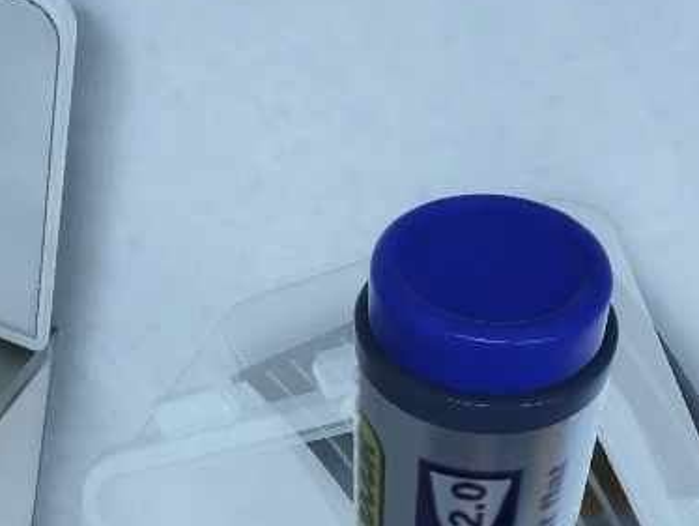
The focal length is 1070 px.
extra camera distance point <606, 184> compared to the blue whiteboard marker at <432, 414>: 6.7 inches
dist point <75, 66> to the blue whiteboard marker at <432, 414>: 8.2 inches
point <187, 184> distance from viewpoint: 10.6 inches
